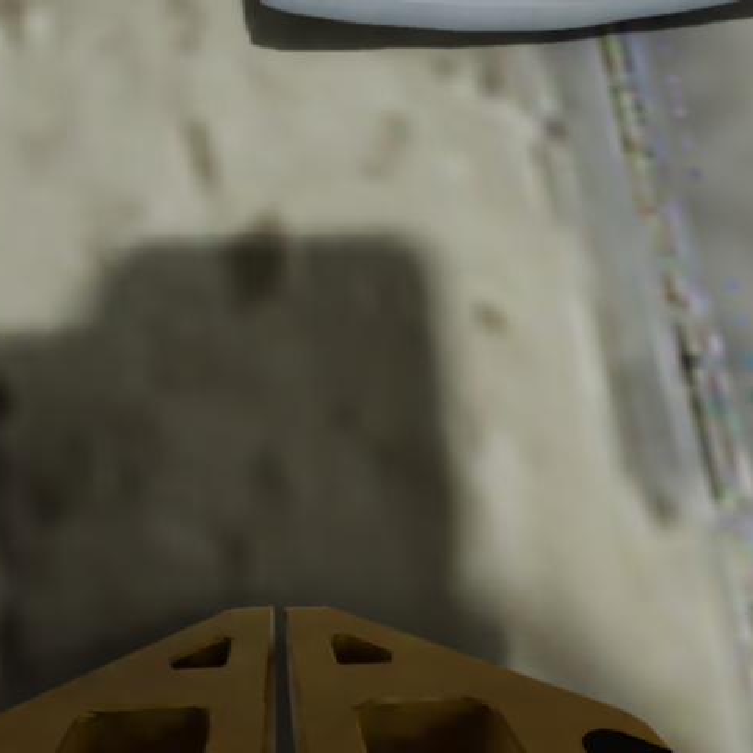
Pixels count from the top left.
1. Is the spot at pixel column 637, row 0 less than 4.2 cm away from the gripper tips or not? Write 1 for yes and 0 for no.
0
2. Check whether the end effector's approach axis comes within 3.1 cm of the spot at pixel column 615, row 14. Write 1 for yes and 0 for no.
0
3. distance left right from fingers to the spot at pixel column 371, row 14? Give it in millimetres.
right: 13
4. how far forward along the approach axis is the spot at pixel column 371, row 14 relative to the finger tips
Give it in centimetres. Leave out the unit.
4.9
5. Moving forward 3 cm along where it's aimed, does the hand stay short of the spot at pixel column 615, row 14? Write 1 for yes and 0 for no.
1
